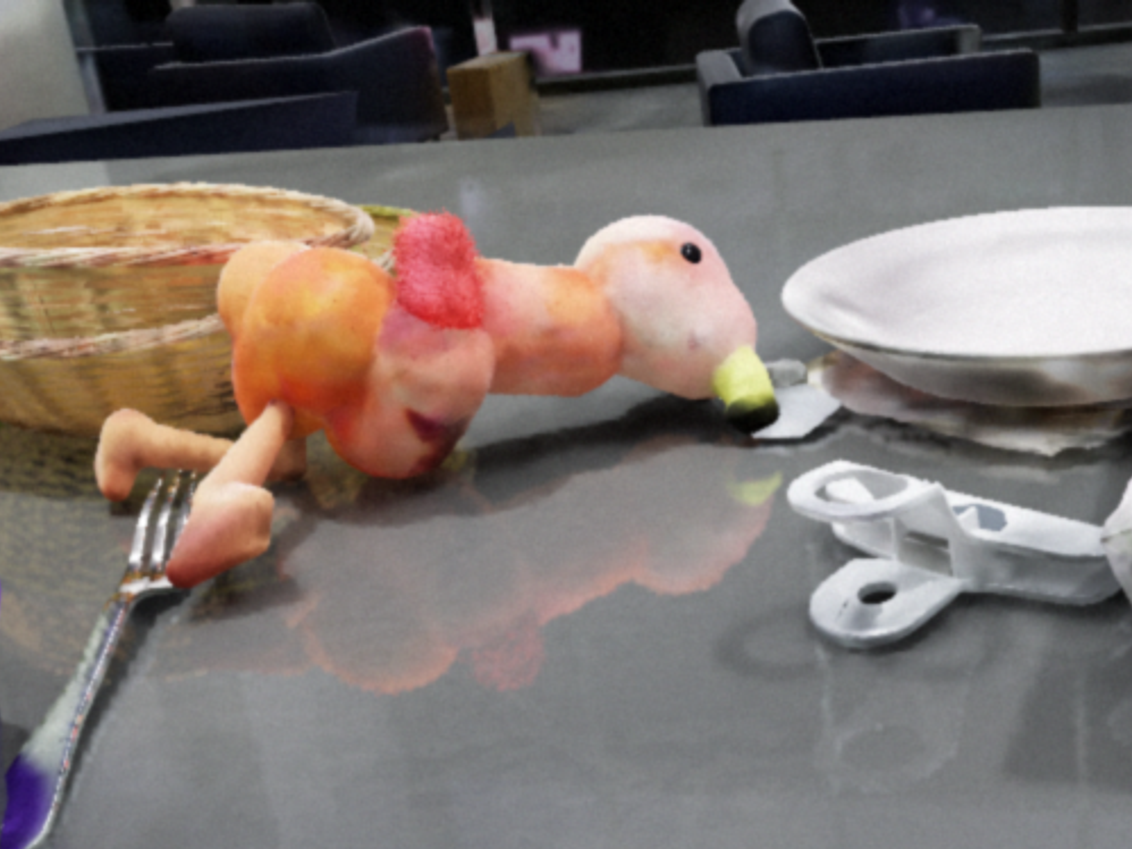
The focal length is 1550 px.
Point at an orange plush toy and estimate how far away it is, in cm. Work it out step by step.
Location: (332, 352)
Opposite edges: (97, 448), (730, 276)
Size in the image = sqrt((730 - 97)**2 + (448 - 276)**2) = 656 px
Physical size ~ 22.9 cm
Depth = focal length * physical size / size in the image = 1550 * 22.9 / 656 = 54.1 cm
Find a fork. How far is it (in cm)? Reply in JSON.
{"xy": [32, 804], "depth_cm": 36.5}
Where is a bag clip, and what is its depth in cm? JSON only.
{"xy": [917, 527], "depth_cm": 43.4}
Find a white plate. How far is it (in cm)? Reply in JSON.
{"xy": [1042, 316], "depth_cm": 64.1}
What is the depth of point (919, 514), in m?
0.424
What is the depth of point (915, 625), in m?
0.405
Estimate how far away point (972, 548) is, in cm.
42.9
